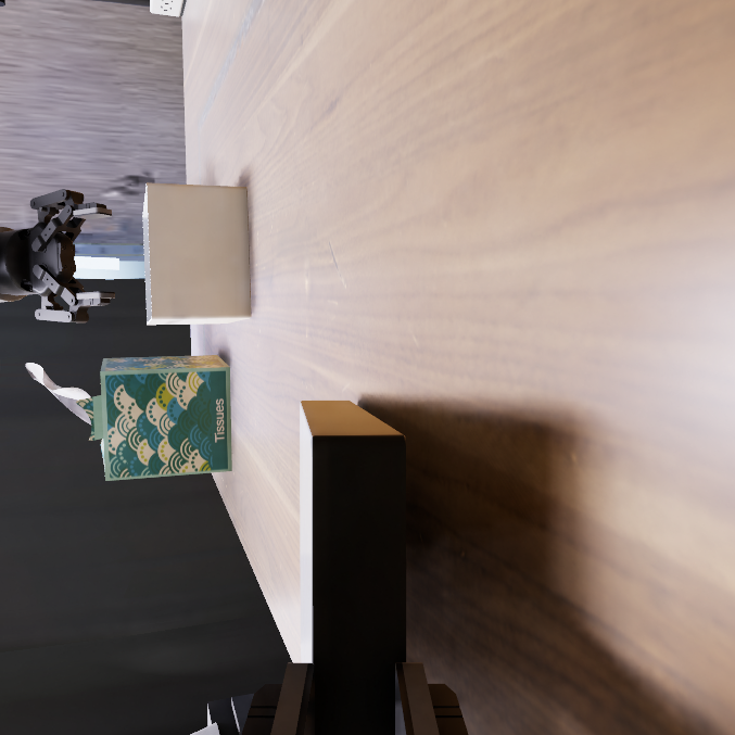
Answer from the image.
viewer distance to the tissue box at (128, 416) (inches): 28.3
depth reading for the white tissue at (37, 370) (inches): 28.9
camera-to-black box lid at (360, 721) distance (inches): 6.9
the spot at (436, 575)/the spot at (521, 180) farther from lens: spot at (436, 575)
